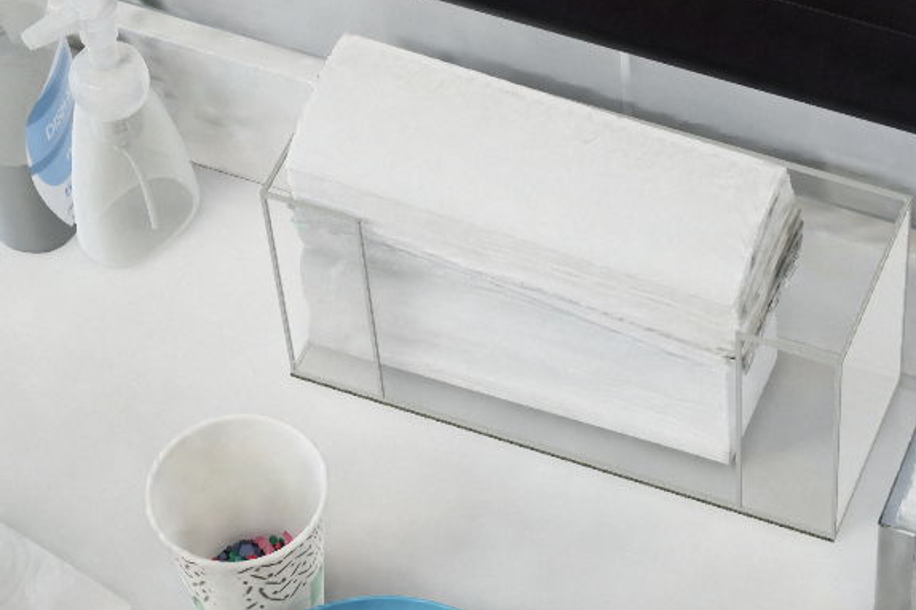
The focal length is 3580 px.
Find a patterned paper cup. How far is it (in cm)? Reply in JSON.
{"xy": [203, 476], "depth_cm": 176.5}
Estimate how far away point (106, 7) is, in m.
1.81
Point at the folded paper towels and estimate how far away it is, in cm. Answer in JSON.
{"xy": [398, 102], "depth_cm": 175.5}
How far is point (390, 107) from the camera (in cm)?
175.4
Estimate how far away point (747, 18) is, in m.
1.20
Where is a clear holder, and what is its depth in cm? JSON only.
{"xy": [813, 371], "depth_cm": 171.9}
